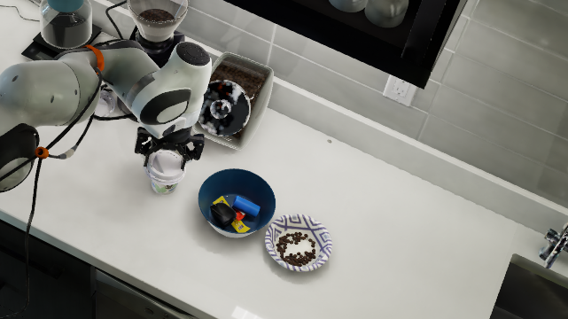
Is the coffee grinder component @ (x=167, y=8) less than 100cm away from where the picture was taken? (Y/N) N
If I'm looking through this camera, how far away is the spot at pixel (x=137, y=311) (cm)? 216cm.
distance from camera to the spot at pixel (x=12, y=255) (cm)? Maybe 218cm.
Give the depth of the glass coffee carafe @ (x=56, y=10) relative to the camera. Use cm. I'd estimate 231cm.
